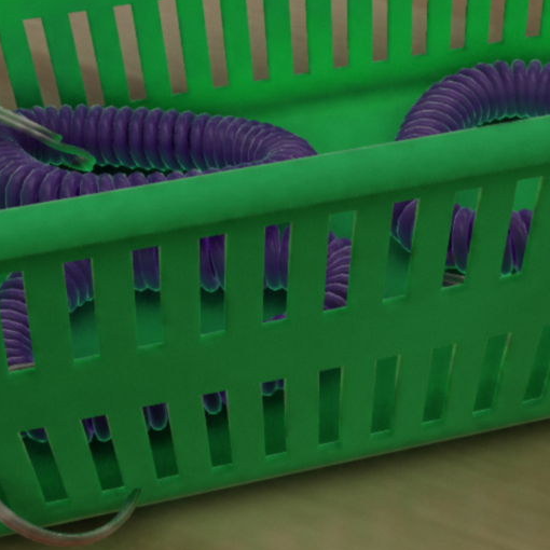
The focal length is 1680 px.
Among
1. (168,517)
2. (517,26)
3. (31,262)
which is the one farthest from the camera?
(517,26)

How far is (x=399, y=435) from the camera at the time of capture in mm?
219

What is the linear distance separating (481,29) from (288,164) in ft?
0.416

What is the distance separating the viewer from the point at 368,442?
21.9 centimetres

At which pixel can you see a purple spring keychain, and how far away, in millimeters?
(26,531), 201 millimeters

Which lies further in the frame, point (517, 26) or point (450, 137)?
point (517, 26)

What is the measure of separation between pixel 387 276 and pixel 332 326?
5.3 centimetres

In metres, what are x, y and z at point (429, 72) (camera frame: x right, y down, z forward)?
(0.027, -0.035, 0.293)

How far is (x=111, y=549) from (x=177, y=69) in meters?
0.114

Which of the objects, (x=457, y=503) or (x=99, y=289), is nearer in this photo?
(x=99, y=289)

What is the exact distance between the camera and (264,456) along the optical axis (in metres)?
0.215

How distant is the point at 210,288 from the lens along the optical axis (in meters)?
0.242

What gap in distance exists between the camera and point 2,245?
16.7 cm

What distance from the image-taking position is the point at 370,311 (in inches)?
7.79

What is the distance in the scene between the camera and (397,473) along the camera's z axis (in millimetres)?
222

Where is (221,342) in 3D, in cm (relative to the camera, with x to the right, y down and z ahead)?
(-0.6, 0.8, 19.5)

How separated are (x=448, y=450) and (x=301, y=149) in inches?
2.03

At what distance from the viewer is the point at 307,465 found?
0.219 metres
